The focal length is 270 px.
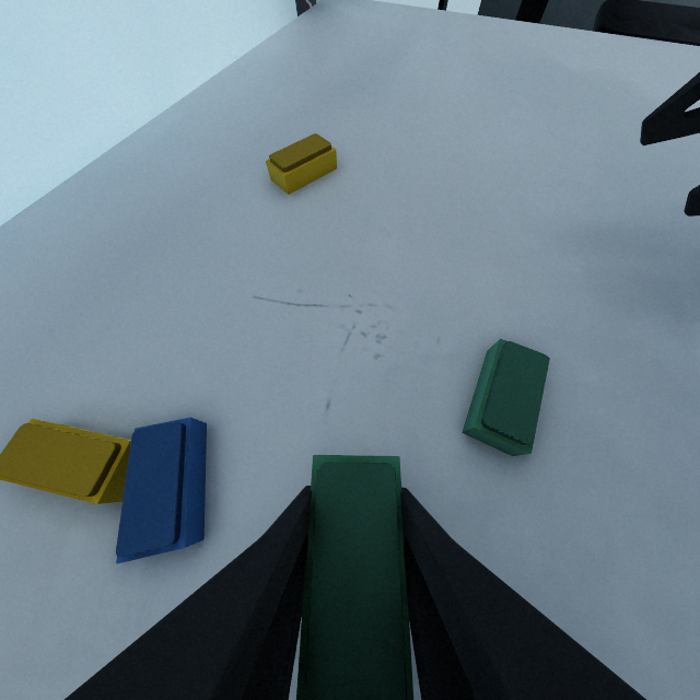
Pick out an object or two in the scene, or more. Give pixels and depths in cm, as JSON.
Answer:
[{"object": "blue brick", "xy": [173, 513], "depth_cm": 13.2}, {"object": "yellow brick", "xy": [312, 162], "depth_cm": 26.3}]

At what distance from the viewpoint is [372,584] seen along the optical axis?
7.9 centimetres

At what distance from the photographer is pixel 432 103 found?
34.5 cm

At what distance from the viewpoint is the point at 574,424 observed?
172 mm

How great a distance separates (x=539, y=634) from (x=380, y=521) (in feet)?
0.163

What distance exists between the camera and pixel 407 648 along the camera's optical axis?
0.077 metres

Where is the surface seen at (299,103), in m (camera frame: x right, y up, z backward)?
(-0.065, 0.316, -0.347)

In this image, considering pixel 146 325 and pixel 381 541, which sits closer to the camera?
pixel 381 541

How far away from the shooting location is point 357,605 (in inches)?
3.04

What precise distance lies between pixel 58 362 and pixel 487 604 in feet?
0.905

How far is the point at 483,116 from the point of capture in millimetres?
330

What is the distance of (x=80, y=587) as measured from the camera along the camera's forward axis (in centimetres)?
13.9

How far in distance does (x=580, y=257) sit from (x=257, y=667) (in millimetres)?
316

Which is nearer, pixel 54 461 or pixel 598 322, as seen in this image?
pixel 54 461

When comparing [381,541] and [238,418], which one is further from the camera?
[238,418]

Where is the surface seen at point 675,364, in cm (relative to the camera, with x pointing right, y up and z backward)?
(22.6, -1.0, -18.9)

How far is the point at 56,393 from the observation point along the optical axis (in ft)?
0.601

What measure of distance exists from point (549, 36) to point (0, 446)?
816 millimetres
